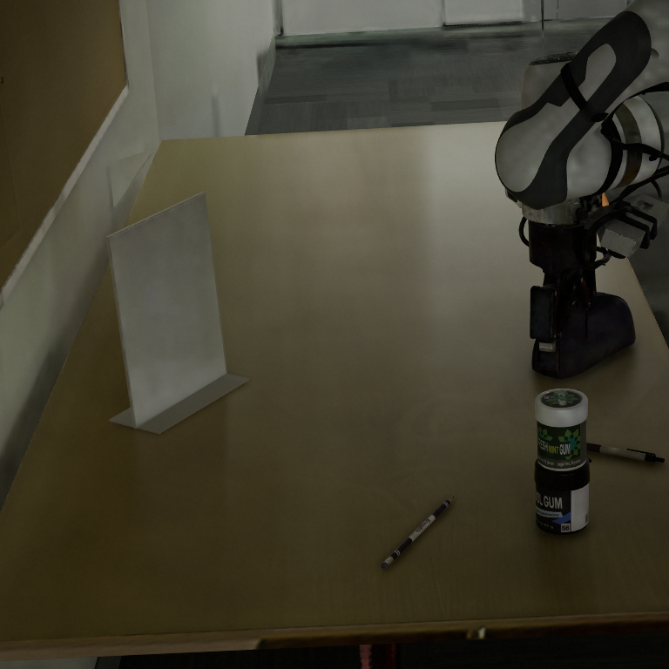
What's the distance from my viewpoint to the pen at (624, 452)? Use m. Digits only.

2.22

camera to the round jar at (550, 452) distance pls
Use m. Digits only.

2.01

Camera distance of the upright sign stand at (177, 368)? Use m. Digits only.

2.45

